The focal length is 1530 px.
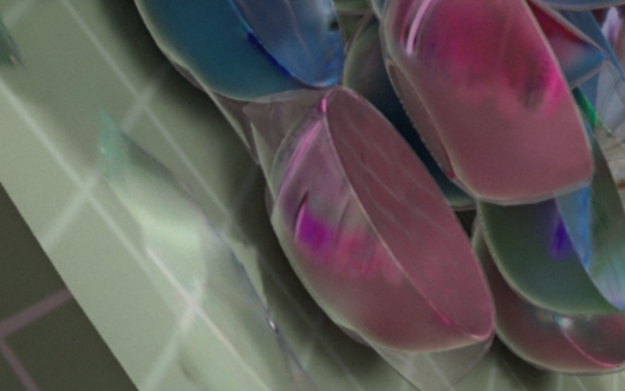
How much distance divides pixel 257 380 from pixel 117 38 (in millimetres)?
102

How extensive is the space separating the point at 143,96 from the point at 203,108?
30 mm

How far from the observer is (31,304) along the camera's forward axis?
1.207ft

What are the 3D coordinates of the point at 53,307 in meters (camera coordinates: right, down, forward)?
(-0.062, 0.027, 0.366)

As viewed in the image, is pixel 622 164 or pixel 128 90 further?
pixel 622 164

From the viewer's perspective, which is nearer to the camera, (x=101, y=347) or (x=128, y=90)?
(x=101, y=347)

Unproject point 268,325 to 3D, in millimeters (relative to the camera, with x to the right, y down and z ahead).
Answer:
(-12, 36, 423)

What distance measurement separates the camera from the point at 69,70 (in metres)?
0.395

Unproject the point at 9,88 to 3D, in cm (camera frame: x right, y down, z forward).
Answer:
(-7.3, -2.6, 36.8)

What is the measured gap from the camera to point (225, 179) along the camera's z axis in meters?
0.440

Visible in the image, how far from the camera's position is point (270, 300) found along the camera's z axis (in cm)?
43.0

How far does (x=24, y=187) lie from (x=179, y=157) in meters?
0.071

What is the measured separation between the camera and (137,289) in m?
0.376

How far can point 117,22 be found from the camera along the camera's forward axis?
16.82 inches

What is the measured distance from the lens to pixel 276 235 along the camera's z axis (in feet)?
1.480

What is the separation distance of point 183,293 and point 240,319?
2.4 cm

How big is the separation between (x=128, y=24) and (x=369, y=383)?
0.420ft

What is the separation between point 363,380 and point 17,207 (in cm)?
14.0

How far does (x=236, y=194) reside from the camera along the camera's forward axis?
44.1 centimetres

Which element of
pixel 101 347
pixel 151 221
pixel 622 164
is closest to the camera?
pixel 101 347

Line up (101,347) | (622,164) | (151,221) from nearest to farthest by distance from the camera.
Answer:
(101,347) < (151,221) < (622,164)

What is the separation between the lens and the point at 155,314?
0.378 metres
